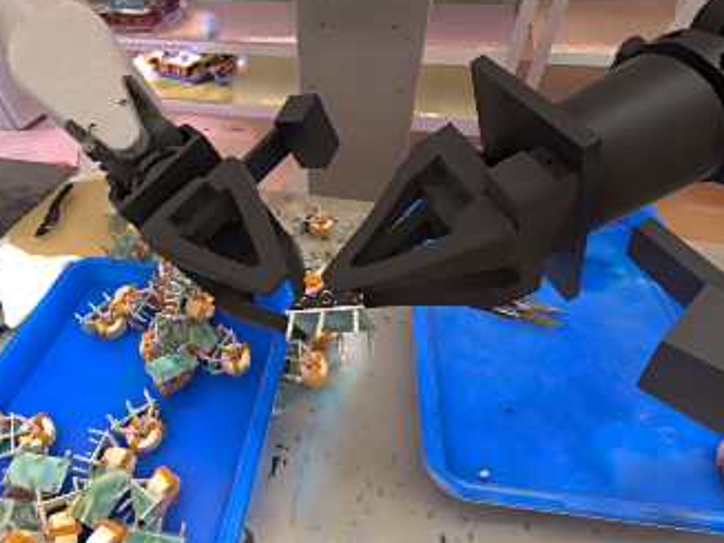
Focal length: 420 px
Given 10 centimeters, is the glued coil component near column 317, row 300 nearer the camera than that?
No.
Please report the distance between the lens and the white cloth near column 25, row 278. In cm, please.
37.9 centimeters.
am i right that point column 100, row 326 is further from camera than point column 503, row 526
Yes.
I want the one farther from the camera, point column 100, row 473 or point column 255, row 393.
Point column 255, row 393.
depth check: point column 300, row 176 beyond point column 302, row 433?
Yes.
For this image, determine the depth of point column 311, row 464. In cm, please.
31.4 centimeters.
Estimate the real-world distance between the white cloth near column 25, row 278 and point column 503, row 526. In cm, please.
48.3 centimeters.
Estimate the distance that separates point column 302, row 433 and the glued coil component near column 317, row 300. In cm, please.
18.5 centimeters.
